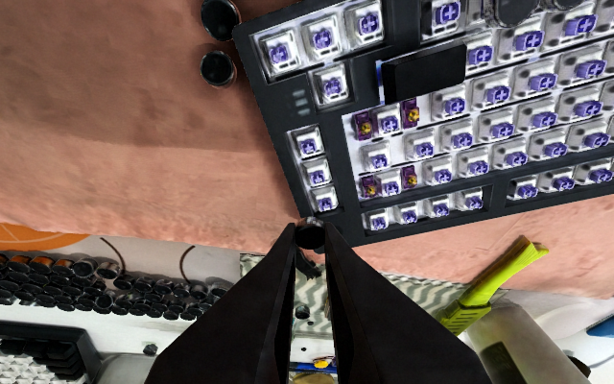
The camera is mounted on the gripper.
The black rectangular keycap near 416,77 is positioned to the gripper's right.
The approach depth from the fingertips to the black rectangular keycap near 416,77 is about 2 cm.
